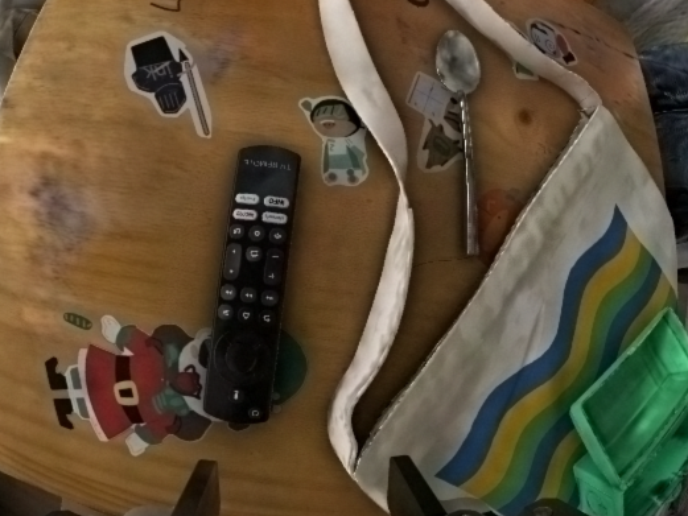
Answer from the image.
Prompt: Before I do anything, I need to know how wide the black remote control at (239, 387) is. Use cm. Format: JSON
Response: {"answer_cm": 3.6}

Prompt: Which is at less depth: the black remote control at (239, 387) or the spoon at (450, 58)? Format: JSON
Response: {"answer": "black remote control"}

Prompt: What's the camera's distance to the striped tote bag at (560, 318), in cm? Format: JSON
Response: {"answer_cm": 21.8}

